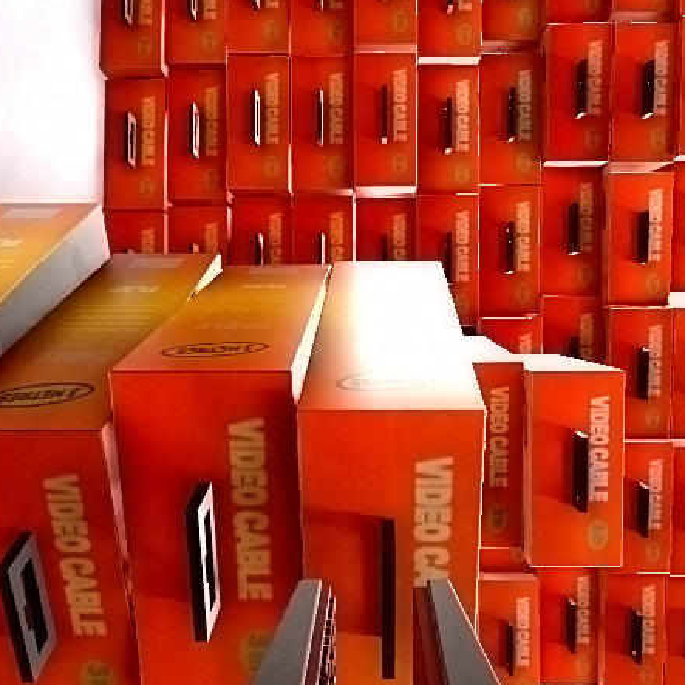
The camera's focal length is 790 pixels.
Operator: Tell me the sideways offset of the video cable box at [563, 408] relative to the end effector. Round it. Reply in plain English.
Robot: About 4 in to the right.
Operator: Am I closer to the spot at [169, 308] or to the spot at [316, 458]? Reply in plain English.
Robot: It would be the spot at [316, 458].
Operator: Give me the range from the camera to the video cable box at [563, 408]. Round it. Reply in plain English.
Robot: The video cable box at [563, 408] sits about 15 in away.
